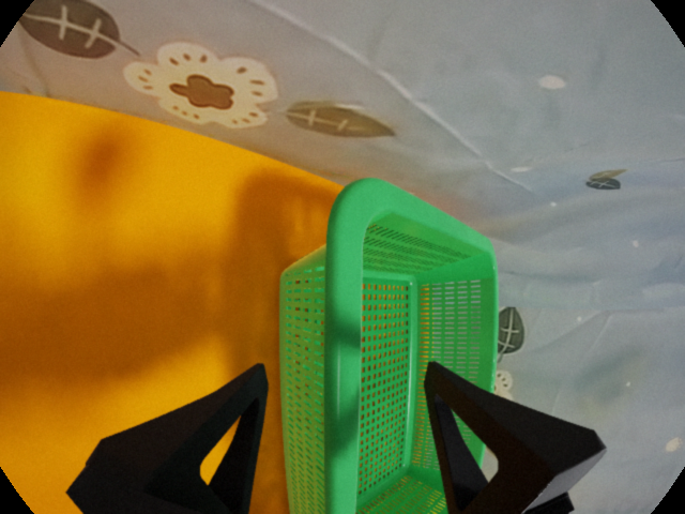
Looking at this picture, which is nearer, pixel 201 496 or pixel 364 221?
pixel 201 496

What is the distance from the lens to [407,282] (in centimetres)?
32.9

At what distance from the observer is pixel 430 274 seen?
32.1 cm

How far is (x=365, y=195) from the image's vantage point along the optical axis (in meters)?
0.127

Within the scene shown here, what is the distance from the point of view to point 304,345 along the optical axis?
0.536 ft

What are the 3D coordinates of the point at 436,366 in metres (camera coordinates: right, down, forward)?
(0.036, 0.043, 0.098)

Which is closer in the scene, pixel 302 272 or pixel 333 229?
pixel 333 229

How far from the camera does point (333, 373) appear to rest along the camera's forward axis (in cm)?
10.5

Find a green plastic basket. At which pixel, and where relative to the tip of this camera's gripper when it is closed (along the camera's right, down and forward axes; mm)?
[380, 256], offset (30, -50, 119)

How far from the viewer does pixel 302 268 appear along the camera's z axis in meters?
0.175

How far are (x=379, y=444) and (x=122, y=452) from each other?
0.304 metres

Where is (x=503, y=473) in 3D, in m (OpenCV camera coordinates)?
(0.039, 0.052, 0.044)

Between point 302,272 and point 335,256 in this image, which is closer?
point 335,256

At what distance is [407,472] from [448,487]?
30.7cm

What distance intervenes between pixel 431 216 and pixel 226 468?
0.575ft

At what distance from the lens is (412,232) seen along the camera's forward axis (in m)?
0.182

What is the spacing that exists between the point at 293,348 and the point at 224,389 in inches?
4.08

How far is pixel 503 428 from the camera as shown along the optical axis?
49 mm
